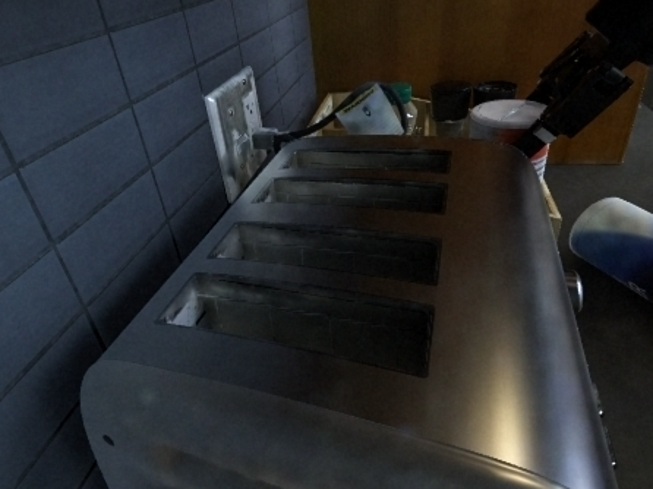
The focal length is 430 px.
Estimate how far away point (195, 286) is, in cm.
24.9
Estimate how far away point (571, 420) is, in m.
0.157
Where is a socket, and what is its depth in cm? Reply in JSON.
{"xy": [234, 117], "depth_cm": 43.4}
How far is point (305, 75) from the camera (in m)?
0.698
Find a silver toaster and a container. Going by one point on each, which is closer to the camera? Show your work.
Silver toaster: pixel (316, 388), depth ≈ 16.9 cm
Container: pixel (448, 97), depth ≈ 62.7 cm
Compare the depths: 16.9 < 62.7
Closer: silver toaster
